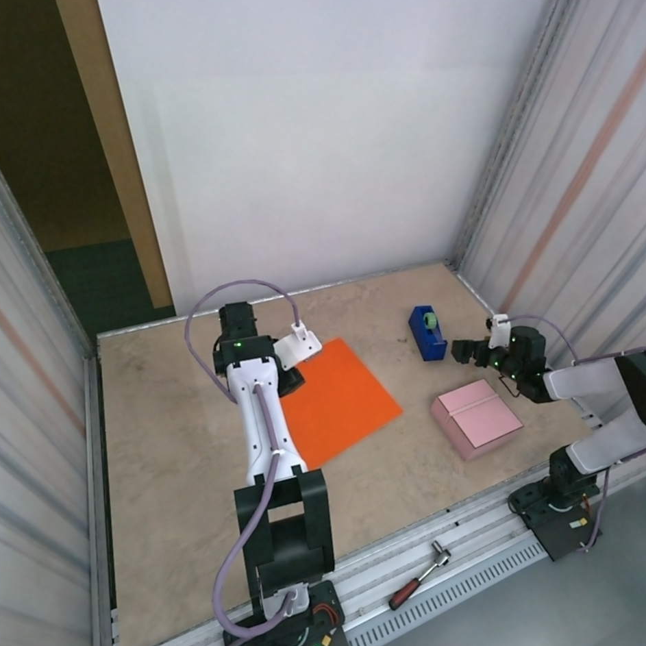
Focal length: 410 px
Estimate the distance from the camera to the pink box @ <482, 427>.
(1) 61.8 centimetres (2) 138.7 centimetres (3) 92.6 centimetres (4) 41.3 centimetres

3

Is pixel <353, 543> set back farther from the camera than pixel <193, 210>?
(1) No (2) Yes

1

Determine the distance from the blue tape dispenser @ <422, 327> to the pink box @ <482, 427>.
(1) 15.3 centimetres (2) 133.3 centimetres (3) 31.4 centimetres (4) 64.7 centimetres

3

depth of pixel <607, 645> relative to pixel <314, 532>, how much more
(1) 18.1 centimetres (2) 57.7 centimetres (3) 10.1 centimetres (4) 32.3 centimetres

4

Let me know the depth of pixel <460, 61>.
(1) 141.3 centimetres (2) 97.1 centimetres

2

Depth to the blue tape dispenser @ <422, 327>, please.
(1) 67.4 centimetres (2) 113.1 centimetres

2

